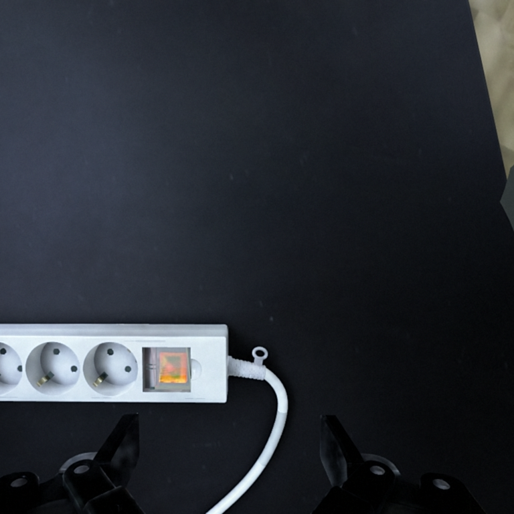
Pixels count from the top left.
(1) Where do I need to move, side to side and up and down, to be pointing at the power strip cable, in m? Answer in JSON. Positive means left and down.
Solution: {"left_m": -0.034, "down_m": 0.071}
(2) Operator question: how far should I jog the arm left/right and up/down to center on the spot at column 1, row 110, in m? Answer in JSON. Positive means left and down.
Solution: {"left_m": 0.186, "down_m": -0.198}
(3) The gripper must shift which way to line up with the white power strip at column 59, row 363, left or right? Answer in JSON.
Solution: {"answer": "left"}
(4) What distance is the white power strip at column 59, row 363 from the camera at, in m? Answer in JSON.
Solution: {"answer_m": 0.262}
